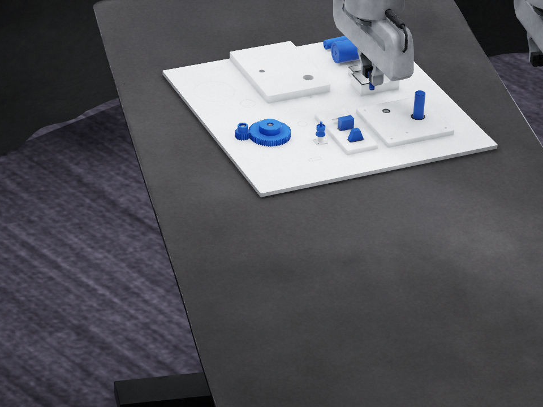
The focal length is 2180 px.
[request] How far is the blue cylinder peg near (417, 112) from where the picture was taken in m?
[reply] About 3.26 metres.
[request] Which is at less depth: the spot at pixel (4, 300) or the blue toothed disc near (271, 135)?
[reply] The blue toothed disc near (271, 135).
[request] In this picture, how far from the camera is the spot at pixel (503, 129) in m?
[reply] About 3.28 metres.
